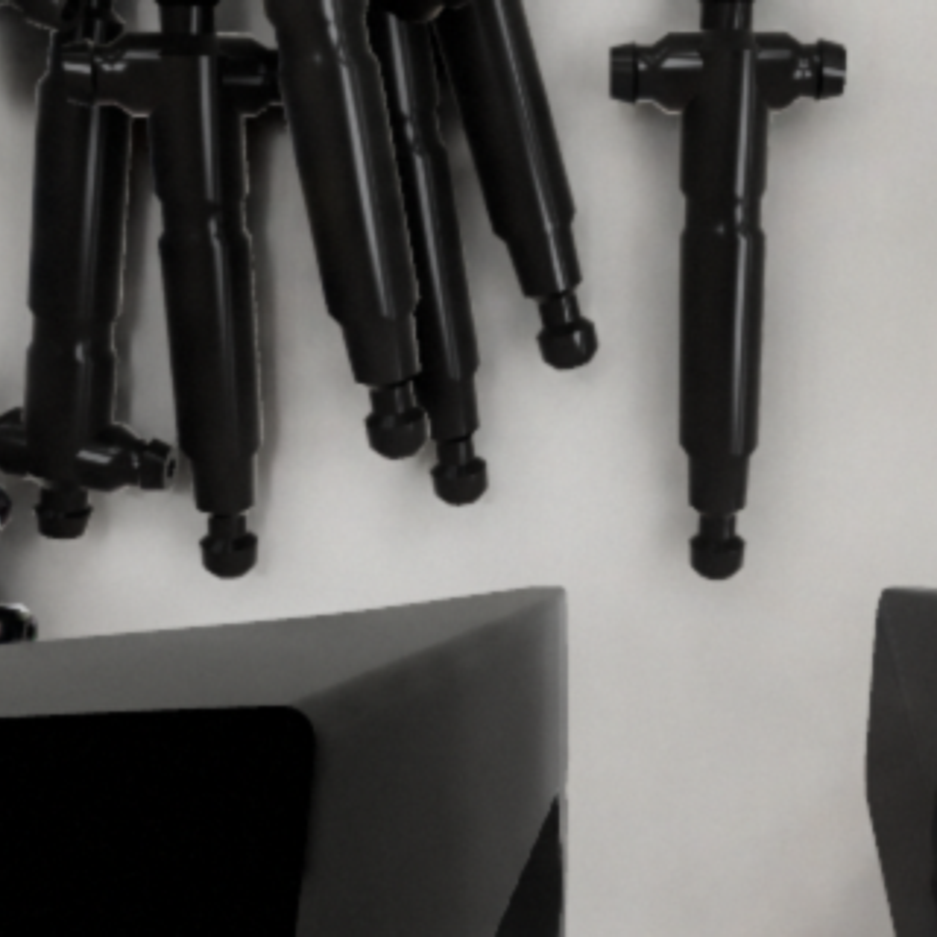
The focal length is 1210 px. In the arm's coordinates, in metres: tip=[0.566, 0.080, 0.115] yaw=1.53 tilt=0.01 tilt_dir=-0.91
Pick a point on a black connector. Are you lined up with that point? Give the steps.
Black connector: at (715, 136)
Going straight down, the gripper lands at: (676, 453)
Offset right in the picture ≈ 0.003 m
Offset up in the picture ≈ 0.032 m
Picture right, in the arm's axes = (cos(yaw), sin(yaw)) = (cos(1.53), sin(1.53)) = (0.041, 0.999)
Picture up, in the arm's axes = (-sin(yaw), cos(yaw)) = (-0.999, 0.041)
Move = offset right × picture right + offset up × picture up = 0.003 × (0.041, 0.999) + 0.032 × (-0.999, 0.041) = (-0.032, 0.004) m
Goal = tip + move = (0.566, 0.080) + (-0.032, 0.004) = (0.534, 0.084) m
Length of the move = √((-0.032)² + 0.004²) = 0.032 m
Lined up (within 0.02 m)? 0.032 ≥ 0.02, so no
